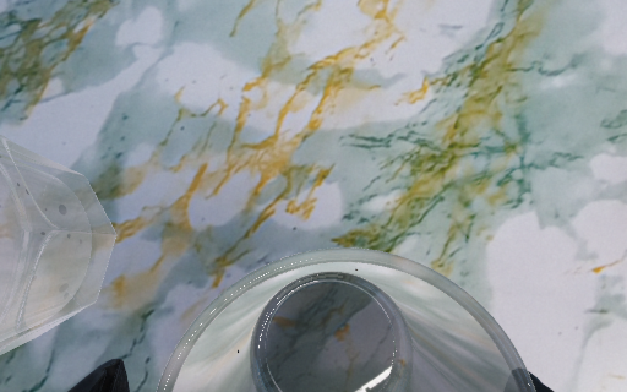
- how far away is the spot at (x=617, y=290) from the camera in this shot
Roughly is fine.
- 16 cm
- how far away is the spot at (x=446, y=271) from the camera in this shot
Roughly is fine.
- 16 cm
- how far away is the spot at (x=518, y=263) from the camera in this shot
Roughly is fine.
- 16 cm
- how far away is the spot at (x=527, y=186) from the camera in this shot
Roughly is fine.
- 16 cm
- how far away is the spot at (x=561, y=262) from the camera in this shot
Roughly is fine.
- 16 cm
- how far away is the spot at (x=267, y=30) from the camera in this shot
Roughly is fine.
- 17 cm
- Find out if the spot at (x=527, y=316) is farther than 9 cm from the camera
Reply YES or NO.
- YES
- Distance between the spot at (x=267, y=30) and the spot at (x=518, y=263) please
Roughly is fine.
- 13 cm
